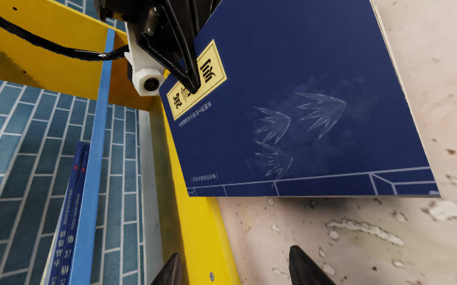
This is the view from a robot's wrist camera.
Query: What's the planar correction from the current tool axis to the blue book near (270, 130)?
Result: You point straight at the blue book near (270, 130) after moving 2.3 centimeters right and 5.4 centimeters up.
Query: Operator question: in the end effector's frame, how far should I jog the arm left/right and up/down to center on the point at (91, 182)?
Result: To line the gripper up with the point at (91, 182) in its own frame, it should move 13.4 centimeters left and 1.2 centimeters down.
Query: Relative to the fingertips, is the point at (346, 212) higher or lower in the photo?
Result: The point at (346, 212) is higher in the photo.
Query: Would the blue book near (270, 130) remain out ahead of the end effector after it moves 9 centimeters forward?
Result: No
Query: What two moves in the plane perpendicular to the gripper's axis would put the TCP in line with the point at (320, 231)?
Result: The alignment correction needed for the point at (320, 231) in the gripper's own frame is 6.8 centimeters right and 2.7 centimeters down.
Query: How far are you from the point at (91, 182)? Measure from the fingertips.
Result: The point at (91, 182) sits 16.0 centimeters from the gripper's fingertips.
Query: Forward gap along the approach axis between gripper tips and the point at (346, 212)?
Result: In the gripper's forward direction, the gap from the tips to the point at (346, 212) measures 3.5 centimeters.
